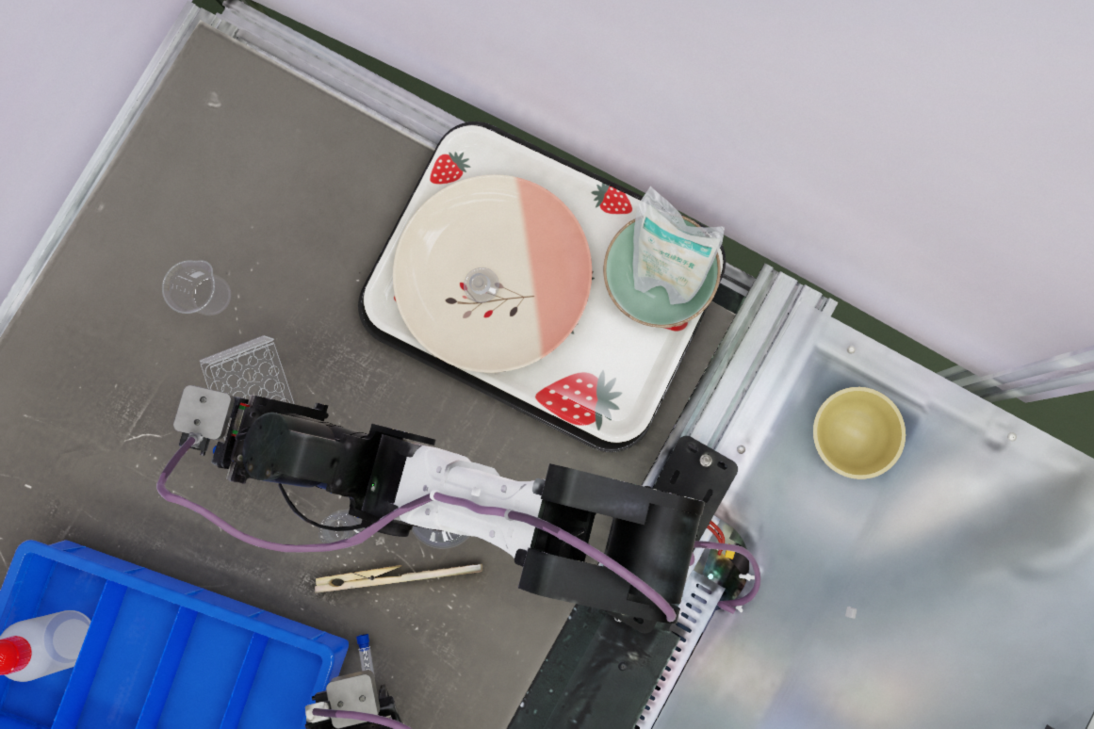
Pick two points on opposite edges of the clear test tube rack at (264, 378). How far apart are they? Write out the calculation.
Real span ≈ 7.5 cm
Edge pixels: (217, 388), (282, 368)
Span in the image = √((282 − 217)² + (388 − 368)²) = 68 px
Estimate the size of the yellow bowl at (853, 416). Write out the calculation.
Real span ≈ 9.4 cm
Edge pixels: (859, 387), (859, 479)
Span in the image = 479 − 387 = 92 px
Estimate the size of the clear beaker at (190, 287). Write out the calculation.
Real span ≈ 7.7 cm
Edge pixels: (162, 287), (229, 287)
Span in the image = 229 − 162 = 67 px
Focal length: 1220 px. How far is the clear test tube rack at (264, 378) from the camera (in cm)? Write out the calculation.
Depth = focal length × real span / span in the image = 1220 × 7.5 / 68 = 134.6 cm
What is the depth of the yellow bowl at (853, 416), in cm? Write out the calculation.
Depth = focal length × real span / span in the image = 1220 × 9.4 / 92 = 124.7 cm
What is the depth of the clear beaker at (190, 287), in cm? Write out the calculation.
Depth = focal length × real span / span in the image = 1220 × 7.7 / 67 = 140.2 cm
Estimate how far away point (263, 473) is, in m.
1.01
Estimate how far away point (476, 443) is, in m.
1.32
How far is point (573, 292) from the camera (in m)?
1.32
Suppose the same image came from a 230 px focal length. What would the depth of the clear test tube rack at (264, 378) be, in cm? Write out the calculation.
Depth = focal length × real span / span in the image = 230 × 7.5 / 68 = 25.4 cm
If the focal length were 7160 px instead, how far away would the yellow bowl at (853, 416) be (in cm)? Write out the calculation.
Depth = focal length × real span / span in the image = 7160 × 9.4 / 92 = 731.6 cm
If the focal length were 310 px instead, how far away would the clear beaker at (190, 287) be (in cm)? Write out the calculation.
Depth = focal length × real span / span in the image = 310 × 7.7 / 67 = 35.6 cm
